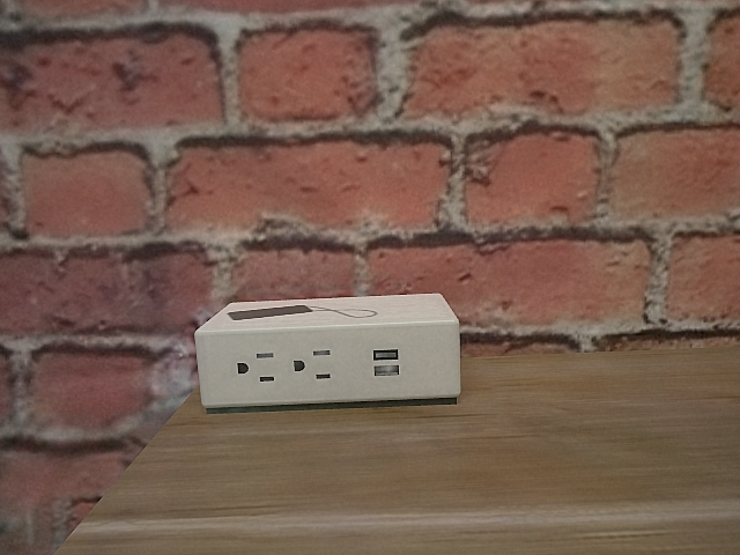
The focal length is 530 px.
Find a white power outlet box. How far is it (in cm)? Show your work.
Position in the image: (279, 334)
Edge pixels: (196, 358), (459, 348)
Size in the image = sqrt((459 - 196)**2 + (358 - 348)**2) = 263 px
True size ~ 13.9 cm
Distance from the camera = focal length * true size / size in the image = 530 * 13.9 / 263 = 28.0 cm
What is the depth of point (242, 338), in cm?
28.0
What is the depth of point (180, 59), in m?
0.35
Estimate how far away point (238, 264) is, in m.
0.37
